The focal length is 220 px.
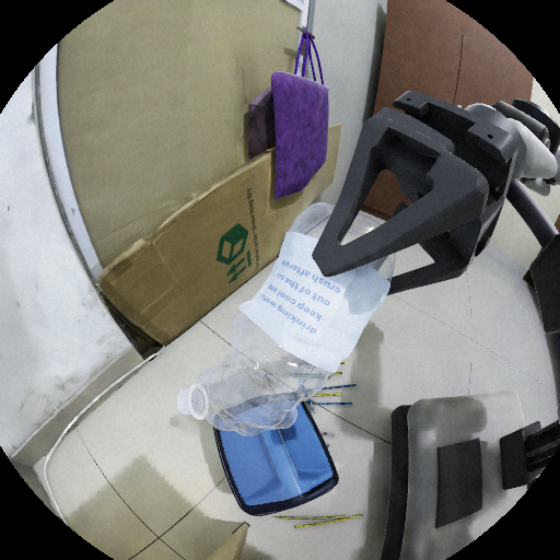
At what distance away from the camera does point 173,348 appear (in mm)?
659

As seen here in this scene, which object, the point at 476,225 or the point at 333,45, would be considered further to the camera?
the point at 333,45

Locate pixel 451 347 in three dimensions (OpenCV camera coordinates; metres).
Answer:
(0.719, 0.283, 0.720)

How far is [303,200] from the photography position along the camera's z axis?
93.9 centimetres

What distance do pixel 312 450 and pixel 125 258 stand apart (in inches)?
19.72

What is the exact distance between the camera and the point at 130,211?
0.439 meters

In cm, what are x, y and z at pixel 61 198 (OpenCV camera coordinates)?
(-42.8, -16.0, 26.9)

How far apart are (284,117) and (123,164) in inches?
17.47

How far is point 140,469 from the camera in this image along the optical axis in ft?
1.173

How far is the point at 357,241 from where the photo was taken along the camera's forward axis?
89 millimetres

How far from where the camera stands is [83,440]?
357 mm

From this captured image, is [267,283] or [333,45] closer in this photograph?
[267,283]

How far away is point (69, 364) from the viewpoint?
0.354 metres

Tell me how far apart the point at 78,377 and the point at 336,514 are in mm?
756

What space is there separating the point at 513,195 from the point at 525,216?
0.52 inches

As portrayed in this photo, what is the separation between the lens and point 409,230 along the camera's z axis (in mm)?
71

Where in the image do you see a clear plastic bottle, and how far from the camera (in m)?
(287, 323), 0.103 m

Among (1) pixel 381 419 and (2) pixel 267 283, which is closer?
(2) pixel 267 283
